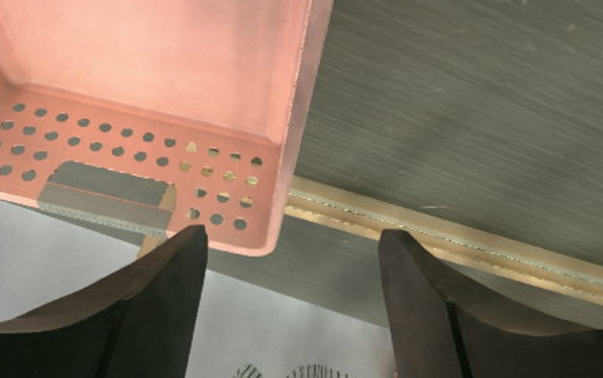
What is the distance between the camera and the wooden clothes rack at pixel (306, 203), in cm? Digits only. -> 41.7
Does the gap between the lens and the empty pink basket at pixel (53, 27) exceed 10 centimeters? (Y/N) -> Y
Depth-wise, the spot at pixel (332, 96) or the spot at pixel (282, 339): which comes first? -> spot at pixel (332, 96)
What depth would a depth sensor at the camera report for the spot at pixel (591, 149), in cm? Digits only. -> 34.0
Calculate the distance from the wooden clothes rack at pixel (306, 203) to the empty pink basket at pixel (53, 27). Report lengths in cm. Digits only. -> 24.9
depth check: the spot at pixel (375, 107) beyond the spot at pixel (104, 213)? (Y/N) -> Y
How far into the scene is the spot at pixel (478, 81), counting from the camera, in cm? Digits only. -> 30.9
